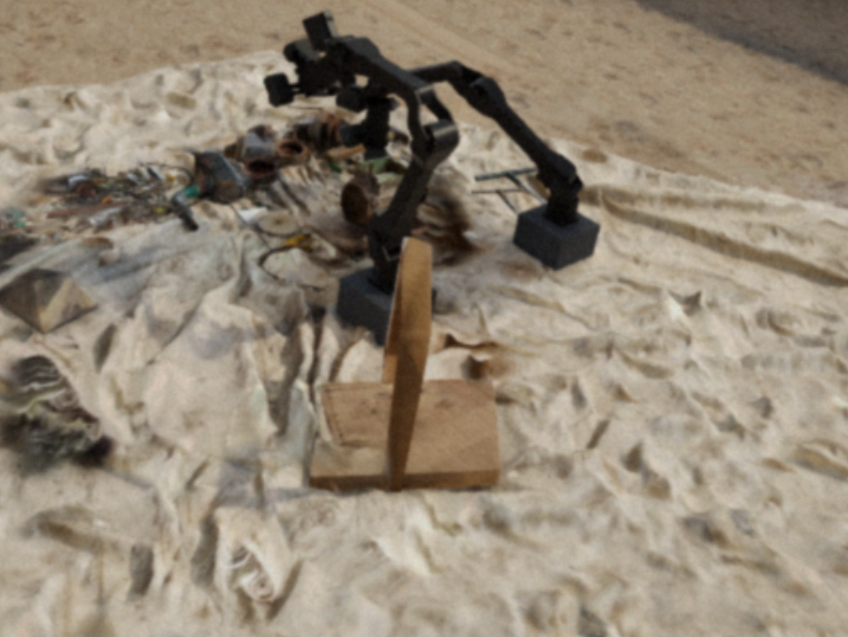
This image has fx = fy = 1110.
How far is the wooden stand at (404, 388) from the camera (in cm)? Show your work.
Actual size ≈ 42.7 cm
Endpoints: (404, 239), (404, 490)
Apparent size = 490 - 239 = 251 px
Distance = focal length × actual size / apparent size = 1110 × 42.7 / 251 = 188.8 cm
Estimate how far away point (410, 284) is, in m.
1.799
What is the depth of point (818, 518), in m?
2.018
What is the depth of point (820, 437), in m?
2.221
